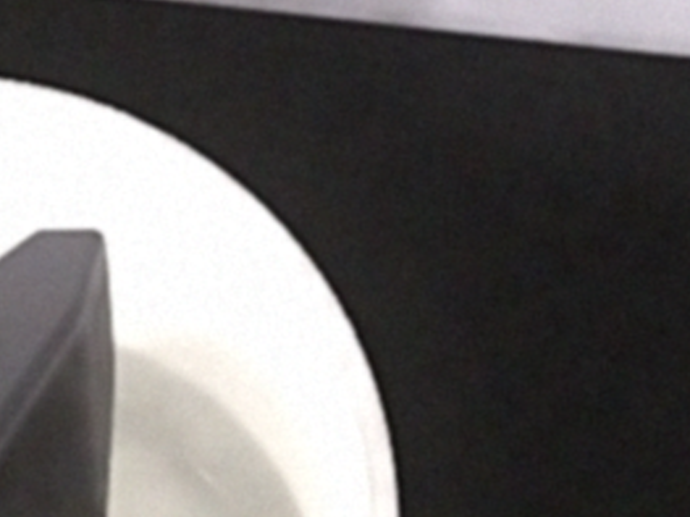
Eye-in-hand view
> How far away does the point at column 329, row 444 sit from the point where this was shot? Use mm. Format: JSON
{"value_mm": 199}
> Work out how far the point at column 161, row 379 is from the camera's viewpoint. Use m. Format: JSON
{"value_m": 0.246}
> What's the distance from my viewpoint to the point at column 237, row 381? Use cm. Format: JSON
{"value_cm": 22.6}
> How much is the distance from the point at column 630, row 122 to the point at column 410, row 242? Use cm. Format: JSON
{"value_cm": 4.0}
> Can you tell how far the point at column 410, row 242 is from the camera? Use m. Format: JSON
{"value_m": 0.270}
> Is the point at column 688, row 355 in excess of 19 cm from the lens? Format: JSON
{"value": true}
